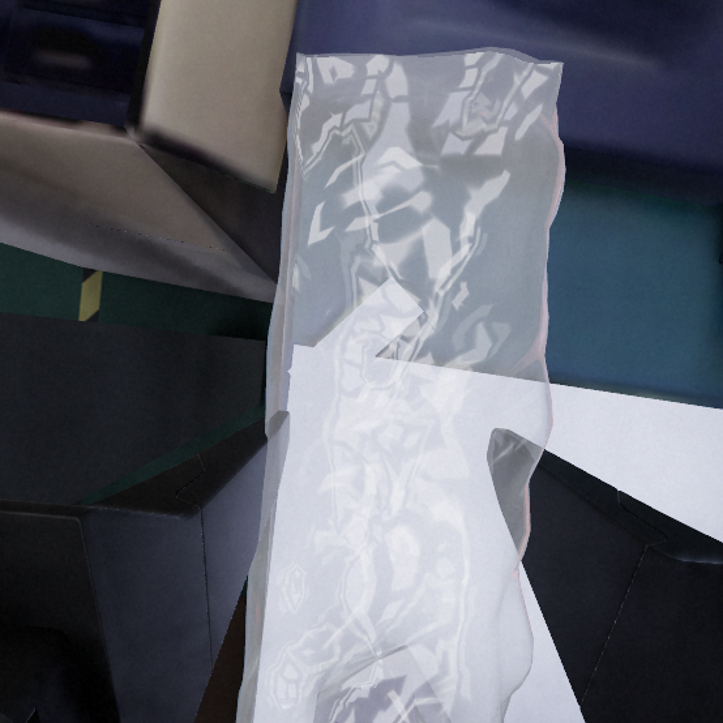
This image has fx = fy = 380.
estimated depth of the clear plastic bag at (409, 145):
3.0 inches.
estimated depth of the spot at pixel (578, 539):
2.9 inches.
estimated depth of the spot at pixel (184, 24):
6.6 inches.
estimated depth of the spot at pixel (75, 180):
9.3 inches.
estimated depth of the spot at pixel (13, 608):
1.5 inches.
